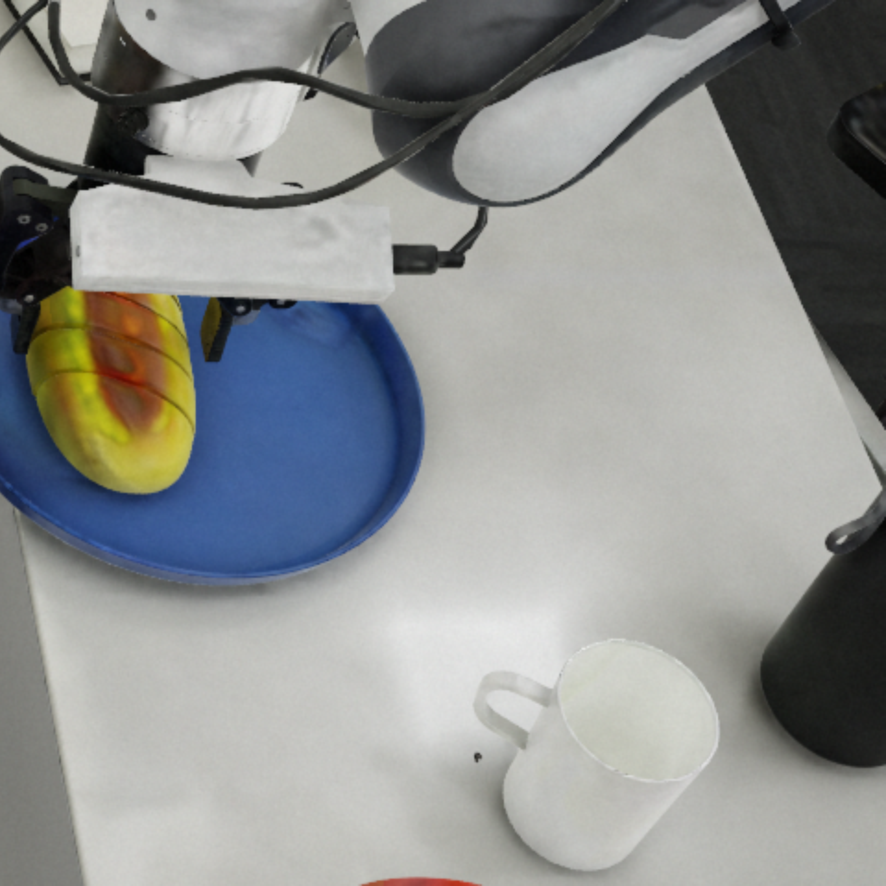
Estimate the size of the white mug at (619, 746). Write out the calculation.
Physical size ≈ 10.0 cm
Opposite edges: (504, 784), (717, 716)
Size in pixels = sqrt((717 - 504)^2 + (784 - 716)^2) = 224 px
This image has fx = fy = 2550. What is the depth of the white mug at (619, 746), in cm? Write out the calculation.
Distance from the camera = focal length * physical size / size in pixels = 2550 * 10.0 / 224 = 113.8 cm
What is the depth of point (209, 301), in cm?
121.9
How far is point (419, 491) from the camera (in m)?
1.24
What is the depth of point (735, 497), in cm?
128.7
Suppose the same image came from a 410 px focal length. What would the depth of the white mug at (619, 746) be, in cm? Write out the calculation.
Distance from the camera = focal length * physical size / size in pixels = 410 * 10.0 / 224 = 18.3 cm
